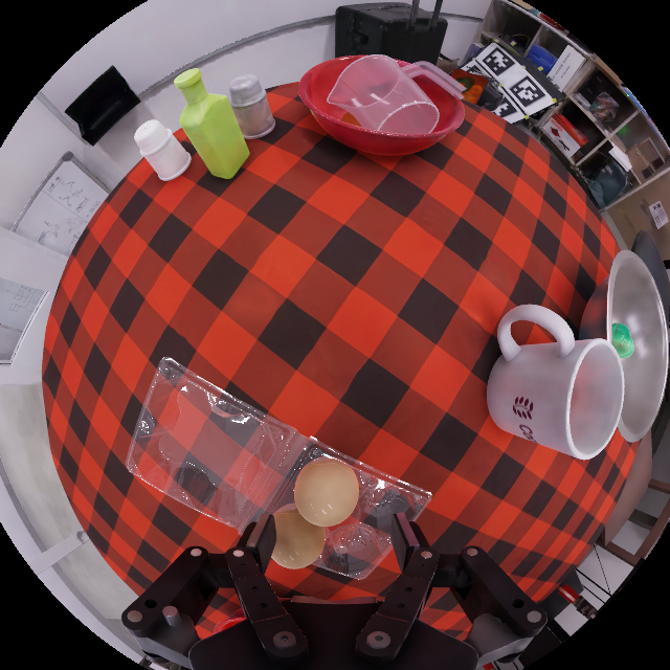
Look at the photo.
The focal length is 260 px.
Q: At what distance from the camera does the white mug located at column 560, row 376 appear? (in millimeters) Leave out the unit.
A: 119
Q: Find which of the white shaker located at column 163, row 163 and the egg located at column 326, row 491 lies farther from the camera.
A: white shaker
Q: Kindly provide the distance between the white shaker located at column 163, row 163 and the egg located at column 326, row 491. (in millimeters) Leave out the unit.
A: 325
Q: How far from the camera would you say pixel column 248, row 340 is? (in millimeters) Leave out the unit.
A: 205
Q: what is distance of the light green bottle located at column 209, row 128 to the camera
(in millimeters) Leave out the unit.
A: 149
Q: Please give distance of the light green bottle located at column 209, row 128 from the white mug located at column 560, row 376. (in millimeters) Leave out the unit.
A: 307
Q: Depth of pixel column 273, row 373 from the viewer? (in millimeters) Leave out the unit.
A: 203
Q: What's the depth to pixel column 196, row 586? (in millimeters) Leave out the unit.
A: 61
